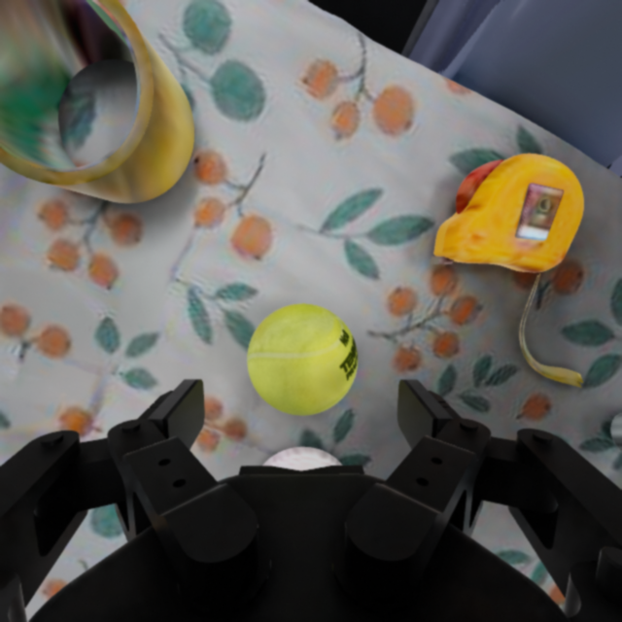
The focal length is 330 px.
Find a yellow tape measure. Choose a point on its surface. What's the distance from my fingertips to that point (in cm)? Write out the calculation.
Where the fingertips would meet: pixel (302, 394), depth ≈ 14.9 cm
Yellow tape measure: pixel (501, 200), depth ≈ 18.7 cm
Forward = object depth - fingertip depth = 18.7 - 14.9 = 3.8 cm
Right of the fingertips ≈ 11.3 cm
Down from the fingertips ≈ -10.2 cm
Distance = √(forward² + right² + down²) = √(3.8² + 11.3² + (-10.2)²) = 15.7 cm
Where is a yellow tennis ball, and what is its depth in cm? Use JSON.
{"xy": [301, 373], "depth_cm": 16.7}
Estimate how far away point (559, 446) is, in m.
0.089
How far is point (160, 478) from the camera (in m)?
0.068
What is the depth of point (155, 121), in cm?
15.8
